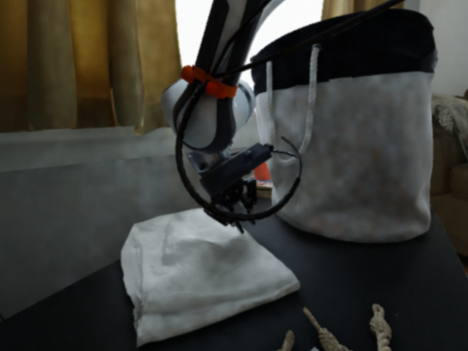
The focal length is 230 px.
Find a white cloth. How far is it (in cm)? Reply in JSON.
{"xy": [183, 277], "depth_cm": 38.2}
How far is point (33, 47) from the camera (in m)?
0.43
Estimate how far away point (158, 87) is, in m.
0.73
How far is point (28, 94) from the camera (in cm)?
43.8
